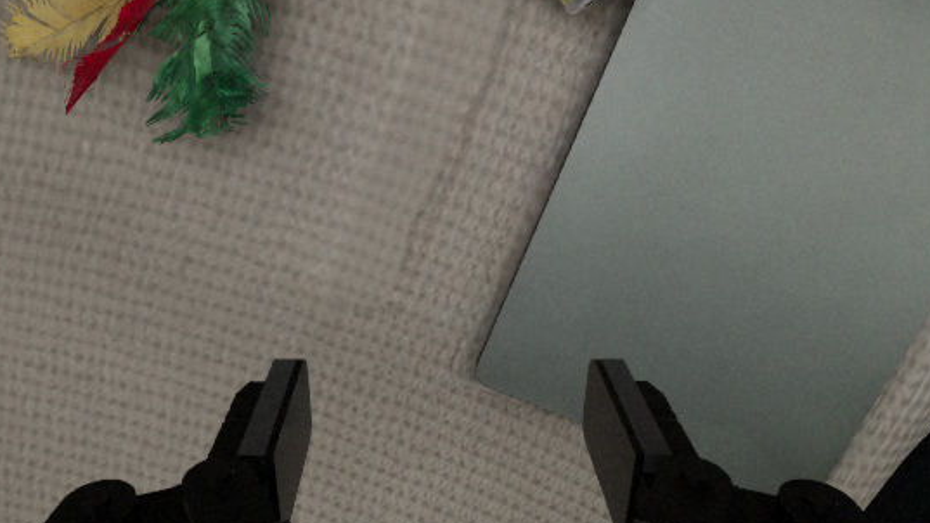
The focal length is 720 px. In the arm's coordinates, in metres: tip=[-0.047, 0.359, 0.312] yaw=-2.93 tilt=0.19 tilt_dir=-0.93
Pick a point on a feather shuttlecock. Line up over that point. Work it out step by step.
Feather shuttlecock: at (129, 4)
Spot straight below the gripper: (468, 222)
Gap right in the picture ≈ -0.148 m
Gap up in the picture ≈ 0.105 m
Picture right, in the arm's axes = (cos(yaw), sin(yaw)) = (cos(-2.93), sin(-2.93)) = (-0.978, -0.210)
Picture up, in the arm's axes = (-sin(yaw), cos(yaw)) = (0.210, -0.978)
Move = gap right * picture right + gap up * picture up = -0.148 * (-0.978, -0.210) + 0.105 * (0.210, -0.978) = (0.167, -0.072) m
Target = tip + move = (-0.047, 0.359) + (0.167, -0.072) = (0.120, 0.287) m
Distance to move = sqrt(0.167^2 + (-0.072)^2) = 0.182 m
Lined up already (within 0.02 m)? 0.182 >= 0.02, so no
